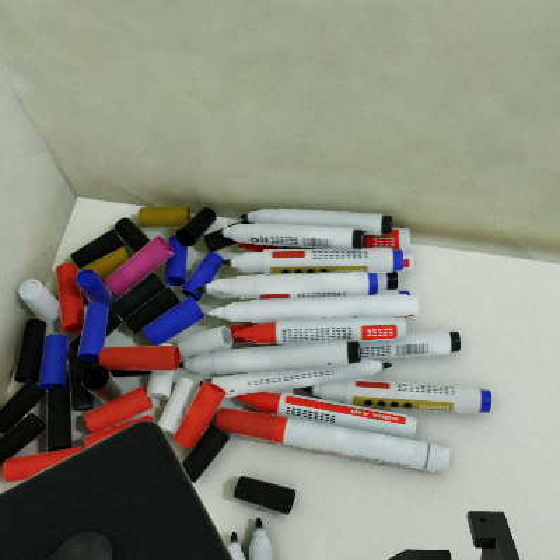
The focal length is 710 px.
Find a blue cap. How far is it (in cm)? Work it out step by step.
Position in the image: (98, 331)
Edge pixels: (88, 361), (99, 302)
Size in pixels = √((99 − 88)² + (361 − 302)²) = 60 px
Actual size ≈ 4.0 cm
Depth = focal length × actual size ÷ size in pixels = 710 × 4.0 ÷ 60 = 47.3 cm
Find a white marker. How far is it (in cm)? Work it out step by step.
Position in the image: (277, 384)
Edge pixels: (219, 387), (391, 365)
Size in pixels = √((391 − 219)² + (387 − 365)²) = 173 px
Actual size ≈ 12.0 cm
Depth = focal length × actual size ÷ size in pixels = 710 × 12.0 ÷ 173 = 49.2 cm
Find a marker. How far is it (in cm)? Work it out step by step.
Position in the image: (273, 314)
Edge pixels: (207, 313), (418, 304)
Size in pixels = √((418 − 207)² + (313 − 304)²) = 211 px
Actual size ≈ 14.8 cm
Depth = focal length × actual size ÷ size in pixels = 710 × 14.8 ÷ 211 = 49.8 cm
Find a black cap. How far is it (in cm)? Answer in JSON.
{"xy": [58, 438], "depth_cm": 46.1}
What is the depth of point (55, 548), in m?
0.119
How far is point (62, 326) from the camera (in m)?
0.497
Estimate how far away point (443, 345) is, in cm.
50.8
